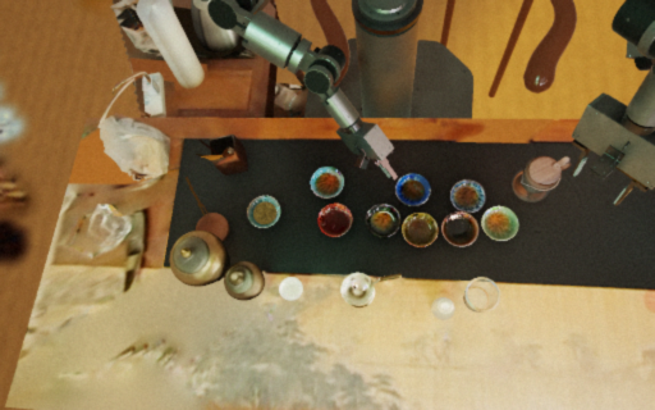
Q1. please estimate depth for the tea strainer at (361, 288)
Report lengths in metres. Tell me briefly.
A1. Looks like 1.17 meters.

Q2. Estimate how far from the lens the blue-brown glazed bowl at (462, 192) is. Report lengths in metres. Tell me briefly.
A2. 1.23 meters, roughly.

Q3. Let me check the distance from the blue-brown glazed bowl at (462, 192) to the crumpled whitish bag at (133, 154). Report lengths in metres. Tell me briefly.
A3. Roughly 0.83 meters in a straight line.

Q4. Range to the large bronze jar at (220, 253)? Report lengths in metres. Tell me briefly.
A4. Roughly 1.14 meters from the viewpoint.

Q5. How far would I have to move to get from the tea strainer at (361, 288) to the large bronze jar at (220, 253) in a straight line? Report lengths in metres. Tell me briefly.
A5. About 0.34 meters, straight-line.

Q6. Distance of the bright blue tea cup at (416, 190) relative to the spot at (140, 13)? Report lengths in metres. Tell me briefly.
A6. Roughly 0.81 meters in a straight line.

